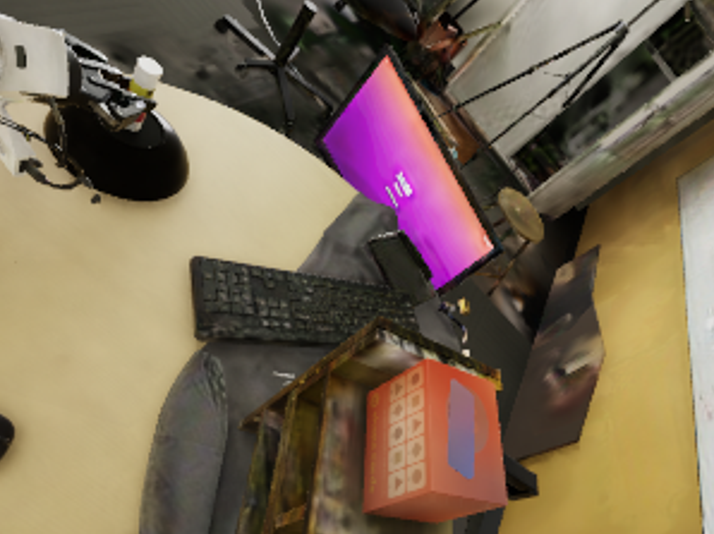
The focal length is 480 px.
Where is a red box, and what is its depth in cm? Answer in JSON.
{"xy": [427, 437], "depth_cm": 42.5}
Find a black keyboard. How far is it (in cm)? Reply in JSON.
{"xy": [286, 312], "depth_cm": 79.9}
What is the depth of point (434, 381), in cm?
45.6
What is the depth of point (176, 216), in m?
0.775
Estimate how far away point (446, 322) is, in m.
1.108
